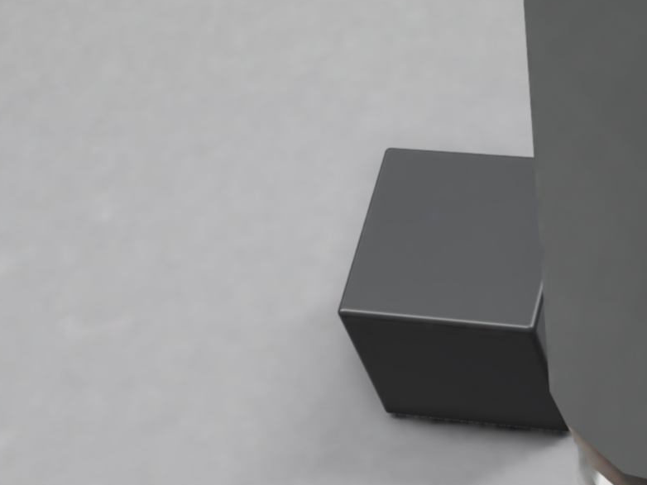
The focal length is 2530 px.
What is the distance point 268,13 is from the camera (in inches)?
21.20

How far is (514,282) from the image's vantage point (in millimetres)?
439

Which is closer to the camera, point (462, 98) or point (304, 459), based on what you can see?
point (304, 459)

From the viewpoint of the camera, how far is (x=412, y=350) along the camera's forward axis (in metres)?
0.450

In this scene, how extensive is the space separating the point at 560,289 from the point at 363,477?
0.957 ft

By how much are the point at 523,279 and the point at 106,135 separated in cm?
12.6

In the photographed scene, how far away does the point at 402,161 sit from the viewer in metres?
0.460

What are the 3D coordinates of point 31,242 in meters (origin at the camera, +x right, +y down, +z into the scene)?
(-0.060, 0.000, 0.521)

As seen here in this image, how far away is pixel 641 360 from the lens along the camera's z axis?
0.573 feet

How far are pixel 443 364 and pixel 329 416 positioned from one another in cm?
3.6

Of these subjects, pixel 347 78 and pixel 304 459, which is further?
pixel 347 78

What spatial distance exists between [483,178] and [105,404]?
0.092 meters

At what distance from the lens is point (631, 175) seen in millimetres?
184

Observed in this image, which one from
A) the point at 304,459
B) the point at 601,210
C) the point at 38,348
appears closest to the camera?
the point at 601,210

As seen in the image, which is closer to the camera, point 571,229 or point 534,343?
point 571,229

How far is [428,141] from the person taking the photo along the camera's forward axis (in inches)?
20.01

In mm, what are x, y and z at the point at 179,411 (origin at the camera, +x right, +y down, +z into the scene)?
(-28, 33, 488)

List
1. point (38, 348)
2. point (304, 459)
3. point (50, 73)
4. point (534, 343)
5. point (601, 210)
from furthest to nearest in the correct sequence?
point (50, 73) → point (38, 348) → point (304, 459) → point (534, 343) → point (601, 210)

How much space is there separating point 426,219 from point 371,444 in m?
0.048

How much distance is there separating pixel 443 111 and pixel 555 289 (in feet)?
1.091

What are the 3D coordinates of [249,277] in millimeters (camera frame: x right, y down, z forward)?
(-15, 7, 501)

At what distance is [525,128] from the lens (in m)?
0.504

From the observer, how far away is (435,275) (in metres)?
0.444
